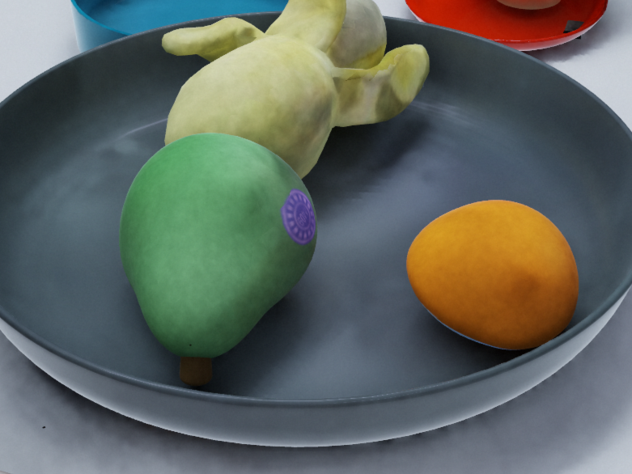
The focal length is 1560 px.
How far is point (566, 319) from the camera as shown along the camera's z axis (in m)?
0.51

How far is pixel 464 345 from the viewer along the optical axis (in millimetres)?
526

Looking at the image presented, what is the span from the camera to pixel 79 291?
1.804 feet

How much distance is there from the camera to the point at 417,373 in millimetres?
514

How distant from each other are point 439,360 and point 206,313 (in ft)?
0.27

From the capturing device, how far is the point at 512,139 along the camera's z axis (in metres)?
0.62

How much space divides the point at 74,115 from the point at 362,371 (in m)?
0.18

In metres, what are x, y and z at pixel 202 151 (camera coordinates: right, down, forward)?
(-0.037, -0.028, 0.510)

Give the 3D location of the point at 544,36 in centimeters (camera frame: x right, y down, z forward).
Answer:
(10.4, -9.1, 71.2)

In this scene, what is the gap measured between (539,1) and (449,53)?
9.9cm

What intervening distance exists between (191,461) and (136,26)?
288mm

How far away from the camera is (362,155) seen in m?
0.62

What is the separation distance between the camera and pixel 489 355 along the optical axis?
0.52 meters

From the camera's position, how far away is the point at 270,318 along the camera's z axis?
538mm

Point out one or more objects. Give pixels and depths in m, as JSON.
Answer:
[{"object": "pale yellow toy food", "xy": [260, 103], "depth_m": 0.560}, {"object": "green pear-shaped toy", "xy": [180, 264], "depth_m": 0.492}]

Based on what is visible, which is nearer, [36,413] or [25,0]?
[36,413]

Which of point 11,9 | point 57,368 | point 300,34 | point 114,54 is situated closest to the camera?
point 57,368

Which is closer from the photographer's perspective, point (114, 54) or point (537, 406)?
point (537, 406)
